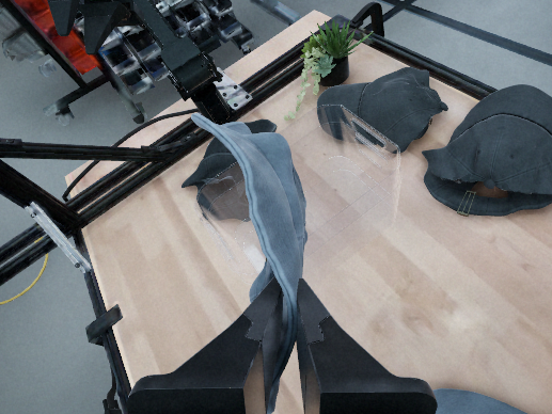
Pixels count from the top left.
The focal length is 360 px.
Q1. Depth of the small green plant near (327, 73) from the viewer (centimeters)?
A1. 68.0 centimetres

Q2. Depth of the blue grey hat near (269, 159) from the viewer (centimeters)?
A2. 22.6 centimetres

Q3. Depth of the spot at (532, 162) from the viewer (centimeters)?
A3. 45.6 centimetres

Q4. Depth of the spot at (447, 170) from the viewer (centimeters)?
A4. 51.2 centimetres

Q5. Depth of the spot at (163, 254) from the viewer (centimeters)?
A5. 64.3 centimetres

